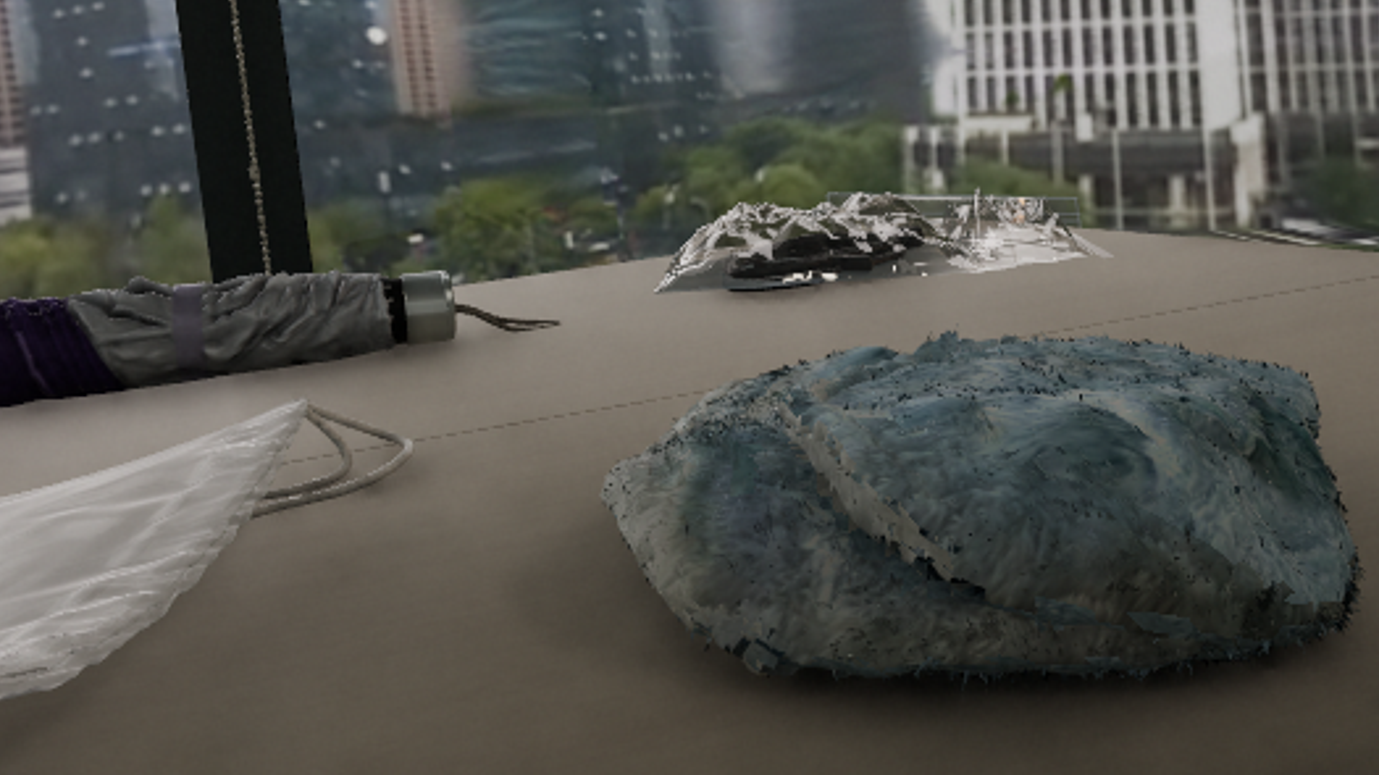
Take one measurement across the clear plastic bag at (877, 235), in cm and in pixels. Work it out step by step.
Physical span ≈ 21.1 cm
Edge pixels: (678, 254), (1060, 219)
Span in pixels = √((1060 - 678)² + (254 - 219)²) = 384 px
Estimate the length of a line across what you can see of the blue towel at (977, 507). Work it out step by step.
Physical span ≈ 13.0 cm
Edge pixels: (617, 520), (1339, 495)
Span in pixels = √((1339 - 617)² + (520 - 495)²) = 722 px
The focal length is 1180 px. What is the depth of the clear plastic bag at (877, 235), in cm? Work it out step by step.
Depth = focal length · physical span / span in pixels = 1180 · 21.1 / 384 = 64.8 cm
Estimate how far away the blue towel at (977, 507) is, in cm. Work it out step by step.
Depth = focal length · physical span / span in pixels = 1180 · 13.0 / 722 = 21.2 cm
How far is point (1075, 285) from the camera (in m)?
0.56
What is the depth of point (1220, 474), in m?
0.20
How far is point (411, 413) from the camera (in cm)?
44.9
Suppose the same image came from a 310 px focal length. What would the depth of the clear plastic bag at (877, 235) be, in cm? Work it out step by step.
Depth = focal length · physical span / span in pixels = 310 · 21.1 / 384 = 17.0 cm
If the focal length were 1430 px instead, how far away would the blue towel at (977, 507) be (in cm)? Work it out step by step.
Depth = focal length · physical span / span in pixels = 1430 · 13.0 / 722 = 25.7 cm
